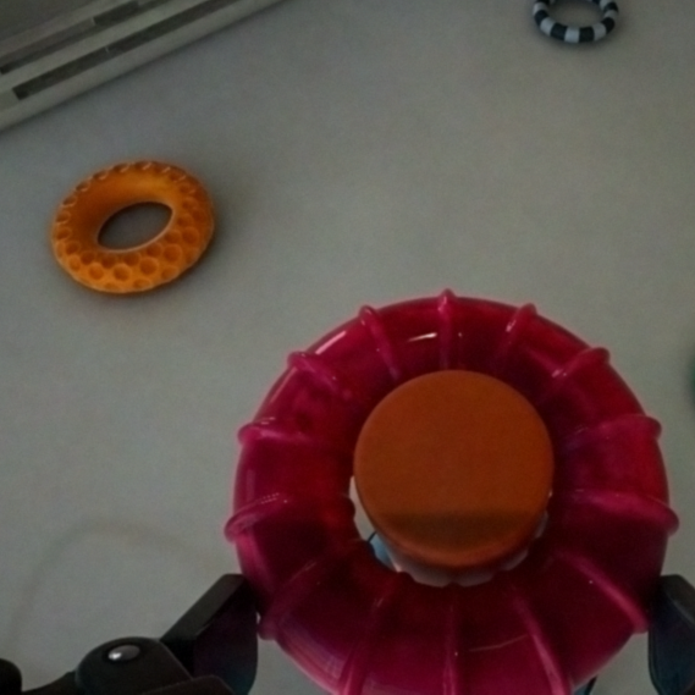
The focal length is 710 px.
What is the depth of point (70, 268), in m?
0.383
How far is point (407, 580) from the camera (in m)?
0.138
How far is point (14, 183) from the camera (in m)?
0.439
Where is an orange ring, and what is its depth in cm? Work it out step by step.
Position in the image: (132, 269)
Edge pixels: (55, 254), (209, 199)
Apparent size = √((209 − 55)² + (254 − 199)²) = 164 px
Real size ≈ 8.8 cm
Depth = focal length × real size / apparent size = 710 × 8.8 / 164 = 38.1 cm
